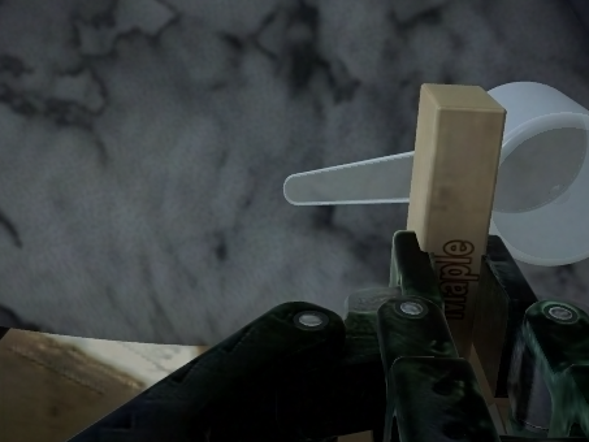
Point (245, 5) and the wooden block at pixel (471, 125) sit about 106 mm from each other.
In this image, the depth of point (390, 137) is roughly 233 mm.
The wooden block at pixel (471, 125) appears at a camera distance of 141 mm.
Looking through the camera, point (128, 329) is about 265 mm away.
